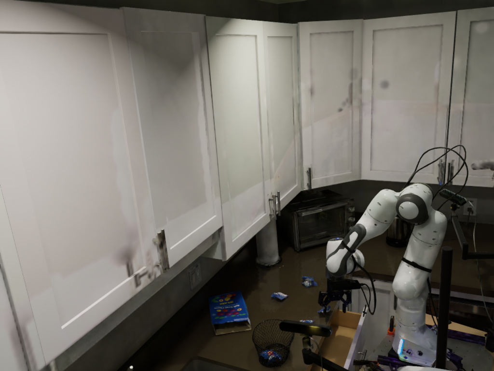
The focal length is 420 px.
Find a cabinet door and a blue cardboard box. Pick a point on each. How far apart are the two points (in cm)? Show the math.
Cabinet door: at (283, 131), depth: about 216.7 cm
Blue cardboard box: at (225, 313), depth: about 201.2 cm
Offset in the image plane: about 93.4 cm
Depth offset = 216.7 - 201.2 = 15.5 cm
Straight-line distance = sqrt(offset in the image plane^2 + depth offset^2) = sqrt(93.4^2 + 15.5^2) = 94.7 cm
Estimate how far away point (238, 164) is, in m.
1.743
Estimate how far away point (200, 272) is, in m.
2.141
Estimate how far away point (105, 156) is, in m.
1.075
